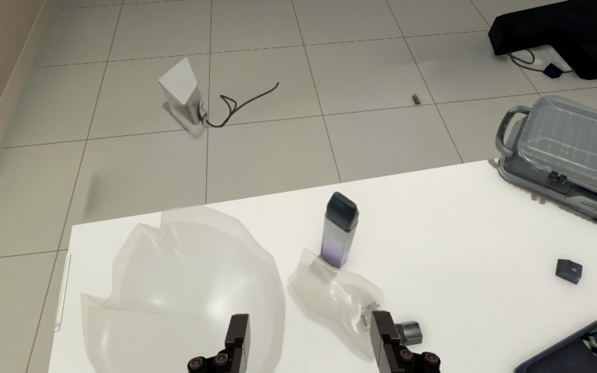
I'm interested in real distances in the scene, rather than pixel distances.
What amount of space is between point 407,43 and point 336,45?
0.332 metres

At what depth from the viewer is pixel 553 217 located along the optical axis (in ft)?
1.148

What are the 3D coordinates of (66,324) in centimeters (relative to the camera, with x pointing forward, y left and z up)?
(30.1, 19.6, -11.7)

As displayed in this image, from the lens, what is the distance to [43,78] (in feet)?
5.106

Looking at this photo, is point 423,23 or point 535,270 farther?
point 423,23

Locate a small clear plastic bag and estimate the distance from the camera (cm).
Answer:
[343, 288], 28.5 cm

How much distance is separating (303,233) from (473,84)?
1.455m

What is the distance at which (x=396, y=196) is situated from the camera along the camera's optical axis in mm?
364

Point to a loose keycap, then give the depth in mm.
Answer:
(570, 270), 311 mm

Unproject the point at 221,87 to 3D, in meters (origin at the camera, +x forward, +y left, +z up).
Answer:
(1.513, 0.325, 0.421)

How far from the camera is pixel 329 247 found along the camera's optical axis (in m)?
0.301

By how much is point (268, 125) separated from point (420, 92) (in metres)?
0.650

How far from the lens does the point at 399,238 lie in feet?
1.115

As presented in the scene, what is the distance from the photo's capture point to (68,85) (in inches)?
60.17

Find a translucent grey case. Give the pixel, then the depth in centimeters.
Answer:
(536, 166), 33.9 centimeters

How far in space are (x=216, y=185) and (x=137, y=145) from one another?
367mm

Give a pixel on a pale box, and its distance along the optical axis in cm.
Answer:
(193, 118), 130.1 cm

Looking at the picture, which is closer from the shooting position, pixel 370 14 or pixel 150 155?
pixel 150 155

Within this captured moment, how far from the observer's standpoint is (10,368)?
94.7 cm

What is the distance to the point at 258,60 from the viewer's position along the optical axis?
1604 millimetres

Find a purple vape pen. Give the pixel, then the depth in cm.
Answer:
(339, 249), 28.9 cm

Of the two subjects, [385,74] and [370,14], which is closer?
[385,74]
